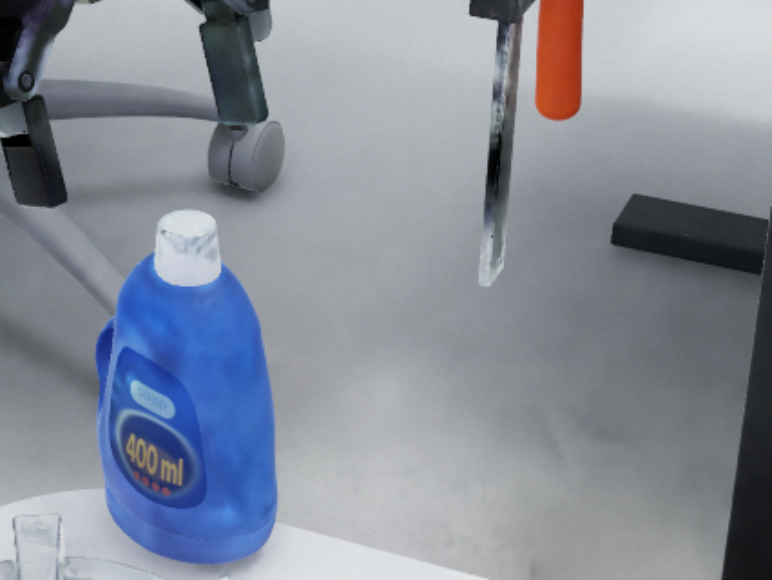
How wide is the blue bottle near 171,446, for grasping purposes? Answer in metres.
about 0.065 m
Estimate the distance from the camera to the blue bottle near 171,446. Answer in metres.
about 0.733 m
